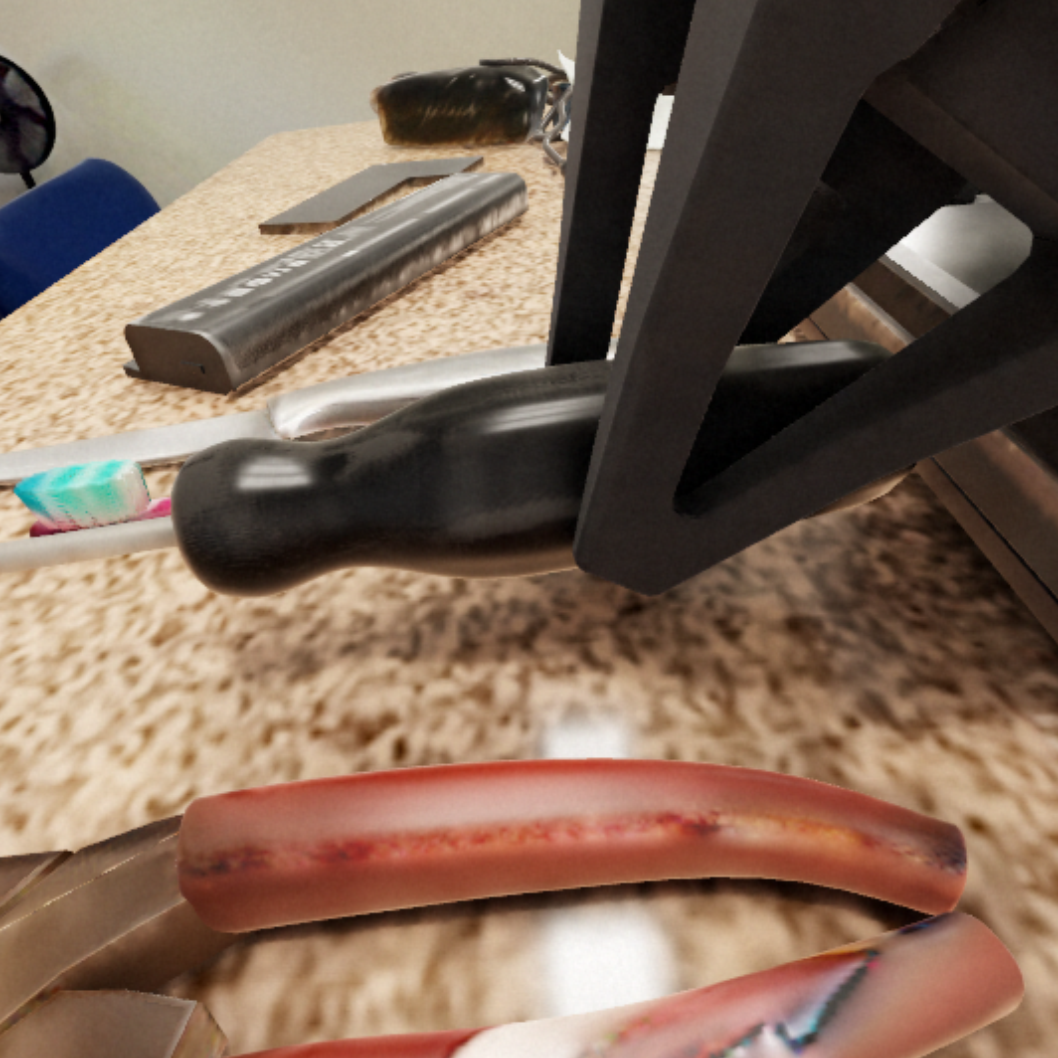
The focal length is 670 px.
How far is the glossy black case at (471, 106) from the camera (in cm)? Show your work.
Actual span ≈ 14.4 cm
Edge pixels: (370, 106), (544, 106)
Span in pixels = 544 - 370 = 174 px
Distance = focal length × actual span / span in pixels = 670 × 14.4 / 174 = 55.4 cm
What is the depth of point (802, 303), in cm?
11.3
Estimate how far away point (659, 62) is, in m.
0.094
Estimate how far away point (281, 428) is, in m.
0.175
